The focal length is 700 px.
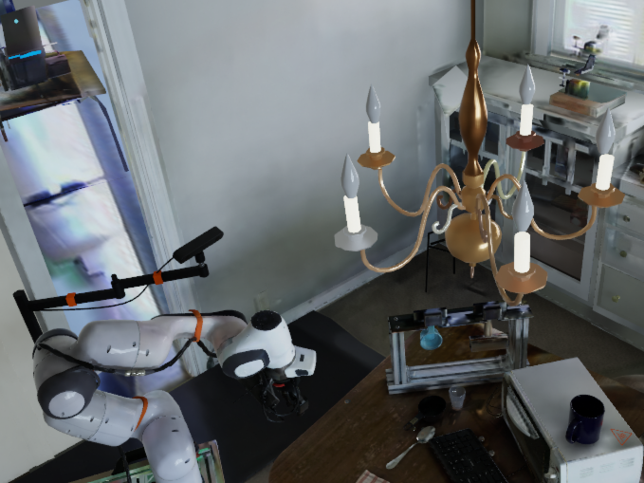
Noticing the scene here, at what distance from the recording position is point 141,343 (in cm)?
146.9

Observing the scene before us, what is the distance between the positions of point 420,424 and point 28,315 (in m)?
1.223

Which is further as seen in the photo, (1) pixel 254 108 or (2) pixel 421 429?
(1) pixel 254 108

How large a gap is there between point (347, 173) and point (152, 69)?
188.3 centimetres

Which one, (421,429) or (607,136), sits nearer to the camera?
(607,136)

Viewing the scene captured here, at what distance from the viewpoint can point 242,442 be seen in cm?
320.1

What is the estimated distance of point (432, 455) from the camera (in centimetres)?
207.4

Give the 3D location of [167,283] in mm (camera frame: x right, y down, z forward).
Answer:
(-740, 200, 3336)

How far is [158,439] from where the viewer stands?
1.596 metres

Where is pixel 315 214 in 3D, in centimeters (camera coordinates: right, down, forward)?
(-3.6, -14.2, 371.9)

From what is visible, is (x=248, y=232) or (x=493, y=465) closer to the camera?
(x=493, y=465)

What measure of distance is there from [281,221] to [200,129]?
0.715 m

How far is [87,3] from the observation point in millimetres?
2628

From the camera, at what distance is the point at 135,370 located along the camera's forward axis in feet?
4.803

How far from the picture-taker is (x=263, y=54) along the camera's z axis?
3143mm

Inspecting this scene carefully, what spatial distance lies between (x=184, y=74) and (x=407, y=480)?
187.1 centimetres

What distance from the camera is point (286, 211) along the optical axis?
3587 millimetres

